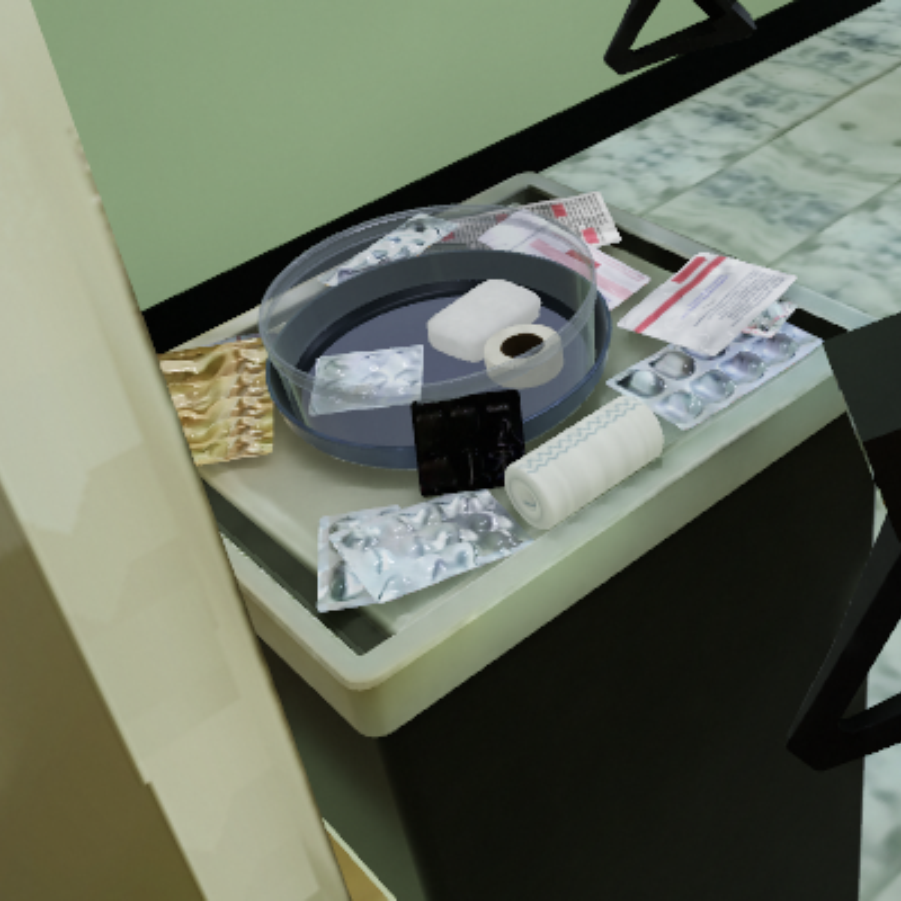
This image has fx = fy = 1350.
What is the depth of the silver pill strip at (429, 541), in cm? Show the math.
Actual size ≈ 8.6 cm
Opposite edges: (351, 570), (508, 512)
Size in the image = √((508 - 351)² + (570 - 512)²) = 167 px
Distance = focal length × actual size / size in the image = 1350 × 8.6 / 167 = 69.5 cm
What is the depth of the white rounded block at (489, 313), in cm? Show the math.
Actual size ≈ 6.6 cm
Opposite edges: (439, 350), (525, 288)
Size in the image = √((525 - 439)² + (350 - 288)²) = 106 px
Distance = focal length × actual size / size in the image = 1350 × 6.6 / 106 = 84.1 cm
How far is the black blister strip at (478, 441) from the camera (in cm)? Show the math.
Actual size ≈ 5.7 cm
Opposite edges: (414, 449), (524, 437)
Size in the image = √((524 - 414)² + (449 - 437)²) = 111 px
Distance = focal length × actual size / size in the image = 1350 × 5.7 / 111 = 69.3 cm
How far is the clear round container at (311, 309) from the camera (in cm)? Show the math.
Actual size ≈ 19.4 cm
Opposite edges: (270, 361), (596, 281)
Size in the image = √((596 - 270)² + (361 - 281)²) = 336 px
Distance = focal length × actual size / size in the image = 1350 × 19.4 / 336 = 77.9 cm
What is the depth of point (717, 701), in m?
0.82
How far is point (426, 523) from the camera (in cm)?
67.5
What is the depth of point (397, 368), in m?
0.79
